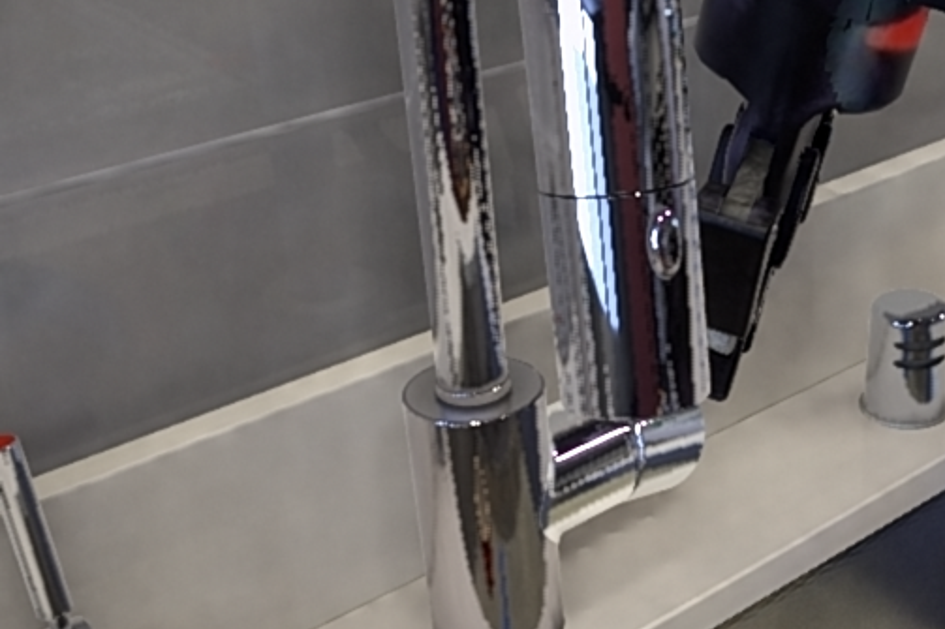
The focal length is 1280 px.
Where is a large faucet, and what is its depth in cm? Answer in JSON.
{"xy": [594, 139], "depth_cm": 20.7}
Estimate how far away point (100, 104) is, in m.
0.414
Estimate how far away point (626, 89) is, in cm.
20.5
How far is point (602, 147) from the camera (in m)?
0.208
